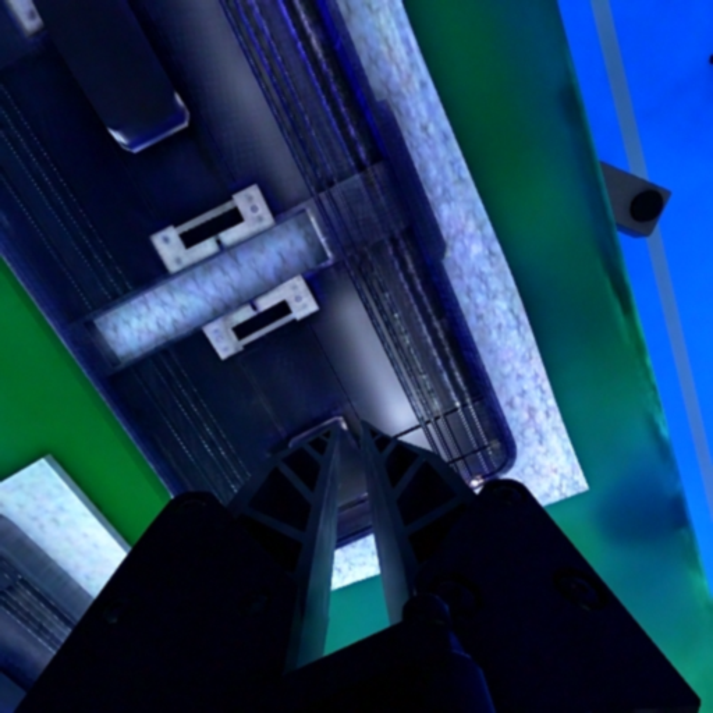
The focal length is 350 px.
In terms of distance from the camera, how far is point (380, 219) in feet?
0.474

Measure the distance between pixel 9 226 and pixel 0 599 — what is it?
0.194 m

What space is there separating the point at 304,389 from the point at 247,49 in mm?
135

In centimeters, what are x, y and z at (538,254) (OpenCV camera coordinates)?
(8.4, -4.7, 16.2)

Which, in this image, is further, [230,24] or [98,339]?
[98,339]

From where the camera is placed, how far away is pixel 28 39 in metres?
0.127

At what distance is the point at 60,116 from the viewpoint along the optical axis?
0.442 feet

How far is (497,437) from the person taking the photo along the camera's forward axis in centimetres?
17.1

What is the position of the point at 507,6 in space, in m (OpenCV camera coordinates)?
(0.060, -0.139, 0.138)

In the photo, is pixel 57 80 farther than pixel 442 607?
Yes

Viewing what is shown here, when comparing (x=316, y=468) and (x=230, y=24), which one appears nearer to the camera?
(x=316, y=468)

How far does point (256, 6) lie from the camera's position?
0.127 m

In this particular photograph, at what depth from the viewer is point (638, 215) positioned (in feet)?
2.174

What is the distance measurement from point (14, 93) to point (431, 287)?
0.178m

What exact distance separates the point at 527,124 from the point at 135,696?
197mm

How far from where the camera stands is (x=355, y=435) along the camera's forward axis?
0.564 ft

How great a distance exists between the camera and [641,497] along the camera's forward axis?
7.68 inches
